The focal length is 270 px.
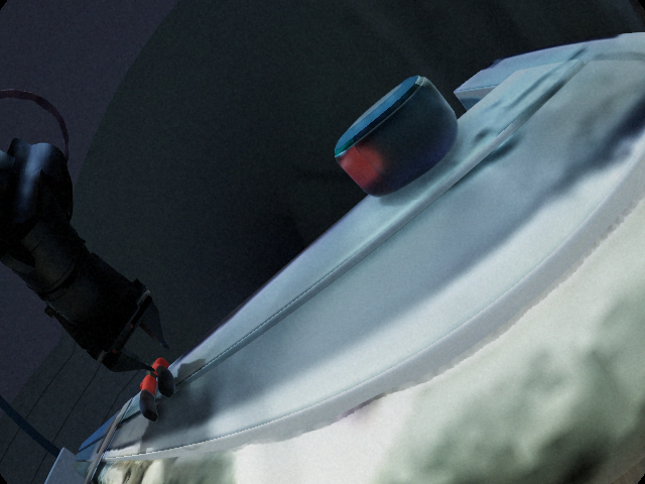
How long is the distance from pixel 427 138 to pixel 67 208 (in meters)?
0.252

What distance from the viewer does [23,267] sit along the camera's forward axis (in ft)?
0.279

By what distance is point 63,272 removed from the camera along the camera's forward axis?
123 millimetres

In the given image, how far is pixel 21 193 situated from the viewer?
0.098 metres

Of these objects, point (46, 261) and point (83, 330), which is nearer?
point (46, 261)

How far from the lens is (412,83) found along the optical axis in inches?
4.64

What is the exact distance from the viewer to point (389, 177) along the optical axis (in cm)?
13.0

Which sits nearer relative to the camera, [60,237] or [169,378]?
[60,237]

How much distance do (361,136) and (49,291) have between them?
0.729 ft

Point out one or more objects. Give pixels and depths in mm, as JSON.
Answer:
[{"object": "small rounded container", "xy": [410, 124], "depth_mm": 112}, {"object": "red handled pliers", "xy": [161, 374], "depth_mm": 198}]

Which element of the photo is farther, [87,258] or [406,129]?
[87,258]

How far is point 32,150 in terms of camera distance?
12.6 cm

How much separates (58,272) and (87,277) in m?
0.029

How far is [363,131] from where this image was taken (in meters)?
0.122

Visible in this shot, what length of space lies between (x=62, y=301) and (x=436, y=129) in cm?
25.7

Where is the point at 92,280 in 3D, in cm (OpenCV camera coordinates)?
(-17.3, 2.9, 15.3)

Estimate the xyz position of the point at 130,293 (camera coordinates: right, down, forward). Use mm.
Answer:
(-163, 44, 191)

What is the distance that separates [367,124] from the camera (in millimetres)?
120
